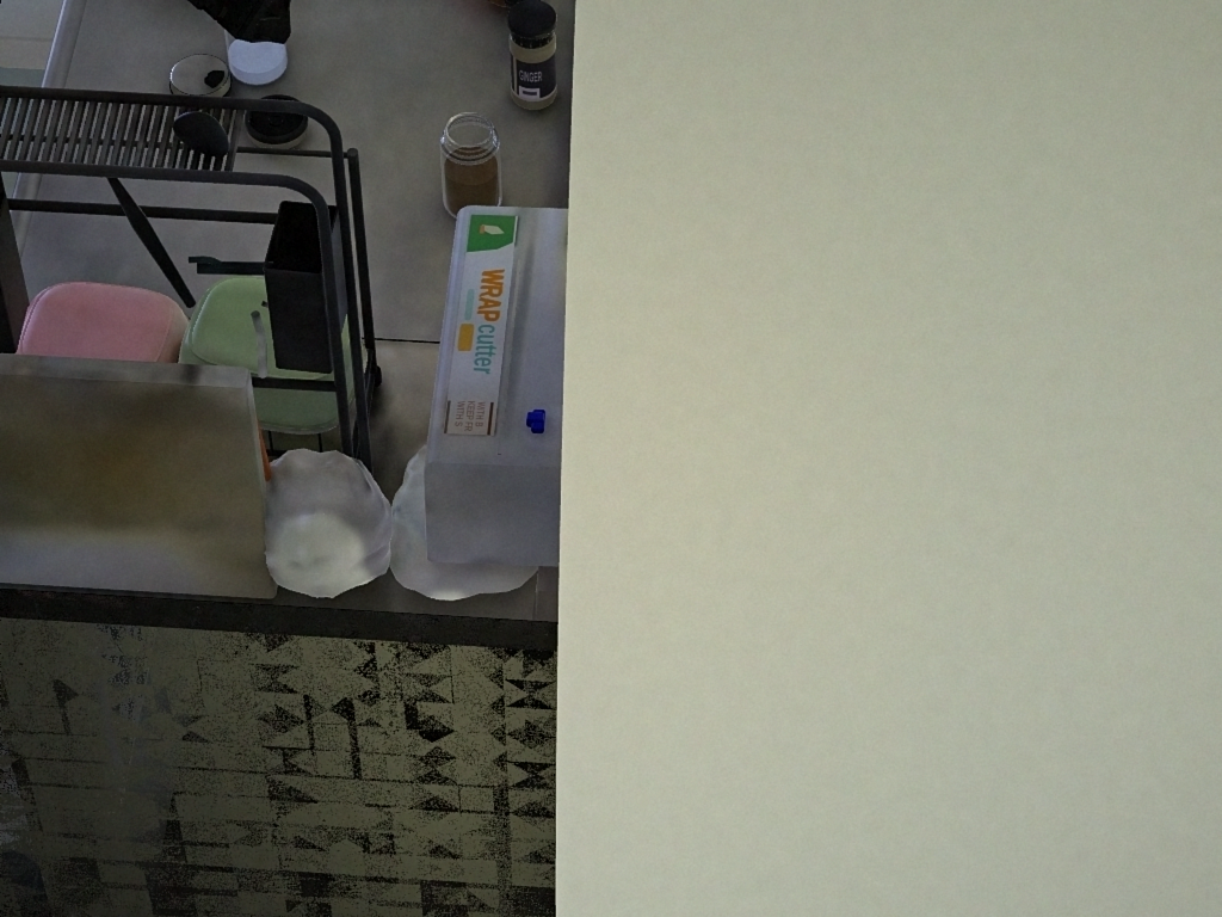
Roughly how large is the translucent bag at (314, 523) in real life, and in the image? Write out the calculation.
Physical size ≈ 9.8 cm
Edge pixels: (264, 522), (392, 525)
Size in the image = √((392 − 264)² + (525 − 522)²) = 128 px
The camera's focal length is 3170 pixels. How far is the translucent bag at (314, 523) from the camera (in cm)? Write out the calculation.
Distance from the camera = focal length × physical size / size in the image = 3170 × 9.8 / 128 = 242.7 cm
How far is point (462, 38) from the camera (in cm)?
286.7
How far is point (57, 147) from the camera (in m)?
2.202
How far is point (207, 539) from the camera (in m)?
2.420
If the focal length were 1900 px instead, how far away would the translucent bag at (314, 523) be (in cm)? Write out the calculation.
Distance from the camera = focal length × physical size / size in the image = 1900 × 9.8 / 128 = 145.5 cm
